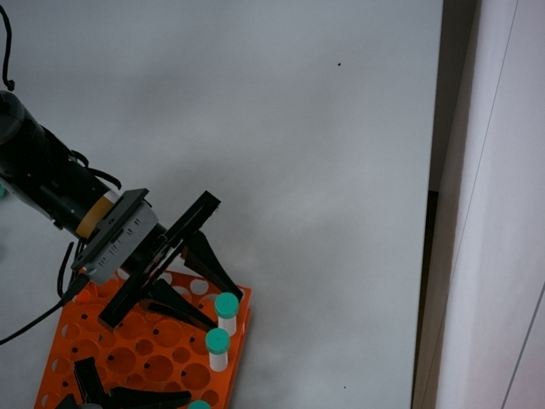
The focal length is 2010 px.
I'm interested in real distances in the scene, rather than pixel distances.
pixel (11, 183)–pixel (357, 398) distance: 1.3 feet
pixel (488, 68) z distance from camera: 6.0 feet
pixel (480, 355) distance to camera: 4.5 feet
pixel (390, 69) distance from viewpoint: 6.9 feet
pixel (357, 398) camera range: 6.4 feet
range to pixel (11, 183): 6.2 feet
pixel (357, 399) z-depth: 6.4 feet
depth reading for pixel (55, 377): 6.2 feet
